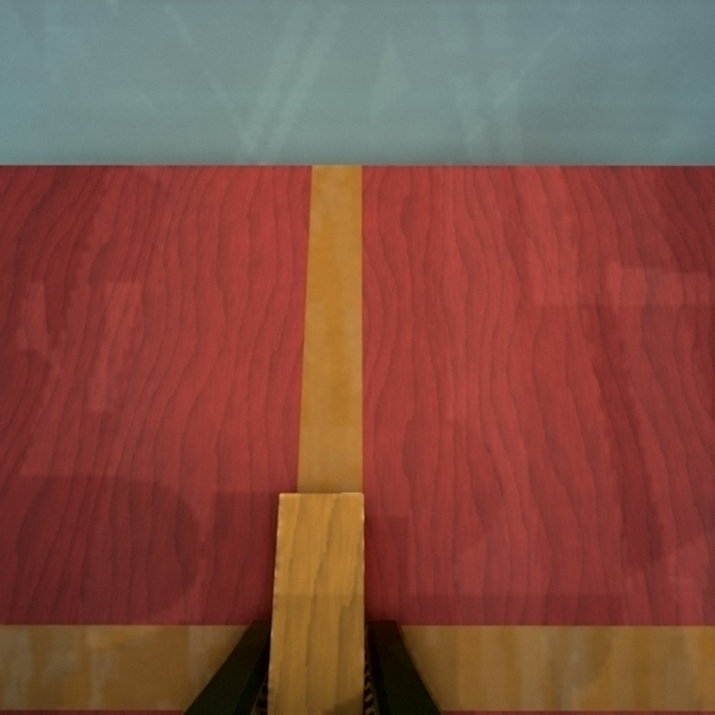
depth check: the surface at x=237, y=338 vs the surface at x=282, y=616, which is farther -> surface at x=237, y=338
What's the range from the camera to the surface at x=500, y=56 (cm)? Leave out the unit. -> 14.9
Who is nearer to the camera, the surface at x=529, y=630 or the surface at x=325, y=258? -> surface at x=529, y=630
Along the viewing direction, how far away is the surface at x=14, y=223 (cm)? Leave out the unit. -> 14.3
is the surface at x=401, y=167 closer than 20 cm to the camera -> Yep.
